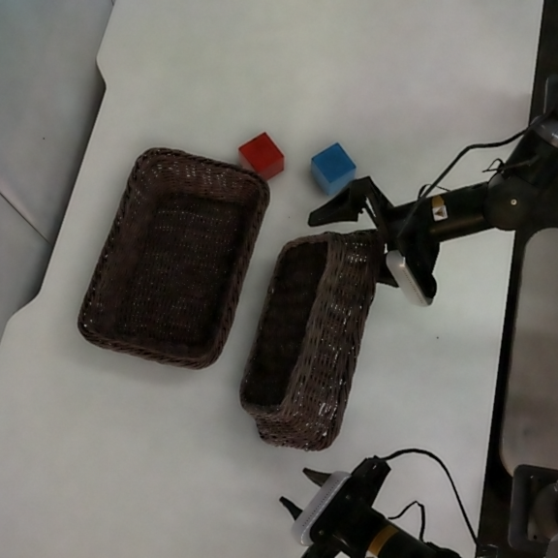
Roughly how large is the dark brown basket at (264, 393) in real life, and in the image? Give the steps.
Physical size ≈ 28.3 cm
Edges: (280, 446), (335, 232)
Apparent size = √((335 - 280)² + (446 - 232)²) = 221 px
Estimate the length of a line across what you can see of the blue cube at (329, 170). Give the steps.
Physical size ≈ 6.3 cm
Edges: (316, 180), (348, 156)
Apparent size = √((348 - 316)² + (180 - 156)²) = 40 px
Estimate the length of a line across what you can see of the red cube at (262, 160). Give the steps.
Physical size ≈ 6.7 cm
Edges: (250, 141), (273, 177)
Apparent size = √((273 - 250)² + (177 - 141)²) = 43 px
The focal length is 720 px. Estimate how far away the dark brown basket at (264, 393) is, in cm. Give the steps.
Depth = focal length · physical size / apparent size = 720 · 28.3 / 221 = 92.2 cm
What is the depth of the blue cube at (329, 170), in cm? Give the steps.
Depth = focal length · physical size / apparent size = 720 · 6.3 / 40 = 113.4 cm
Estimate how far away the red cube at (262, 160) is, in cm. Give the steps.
Depth = focal length · physical size / apparent size = 720 · 6.7 / 43 = 112.2 cm
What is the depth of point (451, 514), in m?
1.001
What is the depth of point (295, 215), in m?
1.097
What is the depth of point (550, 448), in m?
1.315
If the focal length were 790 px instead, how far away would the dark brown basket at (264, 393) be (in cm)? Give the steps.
Depth = focal length · physical size / apparent size = 790 · 28.3 / 221 = 101.2 cm
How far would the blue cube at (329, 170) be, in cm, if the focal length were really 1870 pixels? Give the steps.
Depth = focal length · physical size / apparent size = 1870 · 6.3 / 40 = 294.5 cm
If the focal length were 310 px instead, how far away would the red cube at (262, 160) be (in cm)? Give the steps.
Depth = focal length · physical size / apparent size = 310 · 6.7 / 43 = 48.3 cm
